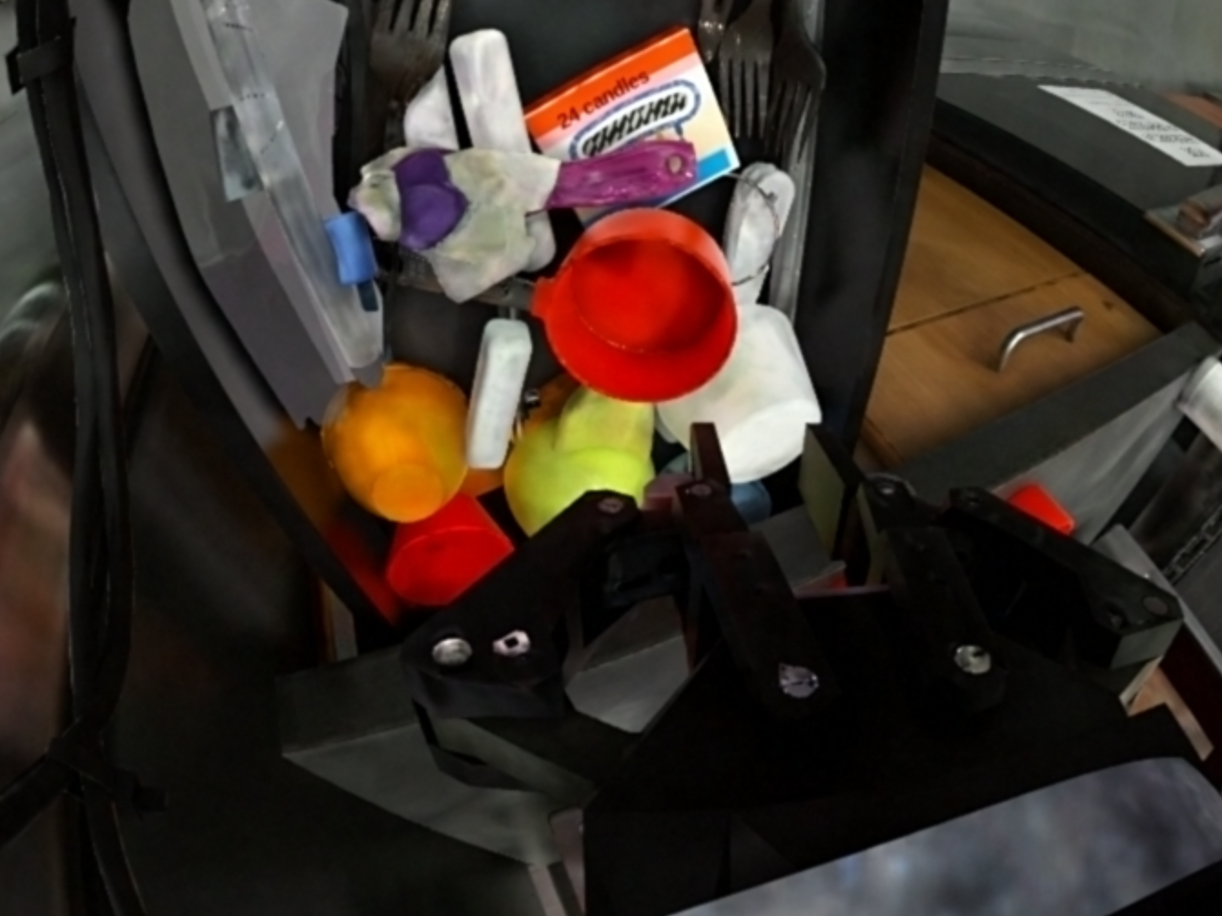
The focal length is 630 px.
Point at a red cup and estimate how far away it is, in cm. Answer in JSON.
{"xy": [676, 315], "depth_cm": 26.7}
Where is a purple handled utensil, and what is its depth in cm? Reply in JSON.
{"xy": [518, 190], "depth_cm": 20.5}
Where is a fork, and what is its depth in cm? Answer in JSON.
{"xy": [754, 35], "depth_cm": 22.5}
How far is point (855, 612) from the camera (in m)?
0.09
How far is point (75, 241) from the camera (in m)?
0.08
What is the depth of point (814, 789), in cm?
6.3
